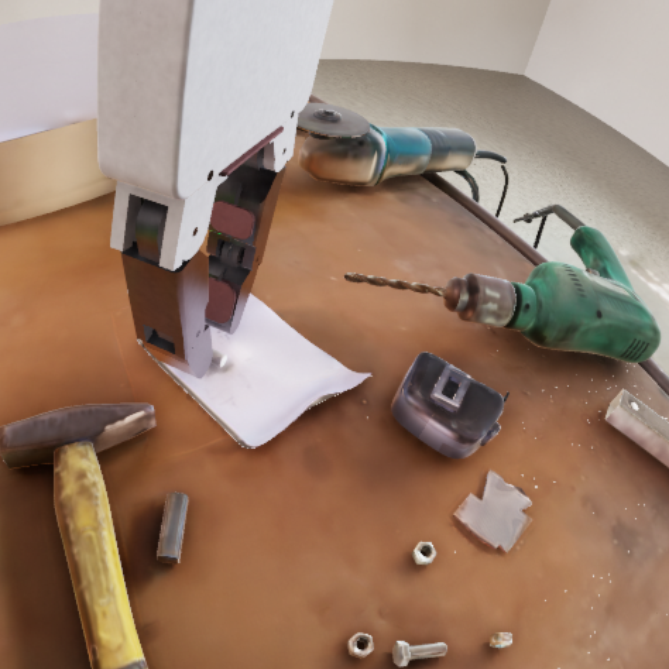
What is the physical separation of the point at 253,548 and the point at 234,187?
0.726ft

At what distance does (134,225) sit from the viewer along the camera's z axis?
22.6cm

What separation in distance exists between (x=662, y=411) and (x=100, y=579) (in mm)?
507

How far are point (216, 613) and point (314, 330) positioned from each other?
0.764ft

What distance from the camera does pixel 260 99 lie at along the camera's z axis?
0.23 m

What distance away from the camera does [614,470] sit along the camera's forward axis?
37.7cm

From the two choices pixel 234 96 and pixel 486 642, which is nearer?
pixel 234 96

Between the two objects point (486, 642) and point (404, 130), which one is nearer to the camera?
point (486, 642)

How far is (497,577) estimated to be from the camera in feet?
0.96

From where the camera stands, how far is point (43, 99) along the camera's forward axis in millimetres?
467

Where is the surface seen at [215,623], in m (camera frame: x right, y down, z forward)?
(-0.064, 0.154, 0.241)

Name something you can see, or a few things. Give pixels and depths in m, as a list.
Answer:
- yellow handled hammer (75,438): 0.277 m
- short grey metal cylinder (172,508): 0.272 m

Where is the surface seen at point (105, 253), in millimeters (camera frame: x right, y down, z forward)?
(-207, -79, 436)

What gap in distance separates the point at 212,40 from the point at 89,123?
0.35m

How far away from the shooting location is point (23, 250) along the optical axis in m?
0.42

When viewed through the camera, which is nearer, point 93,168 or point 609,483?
point 609,483

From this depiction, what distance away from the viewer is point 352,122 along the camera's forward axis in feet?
1.78

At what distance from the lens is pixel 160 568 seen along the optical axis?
256mm
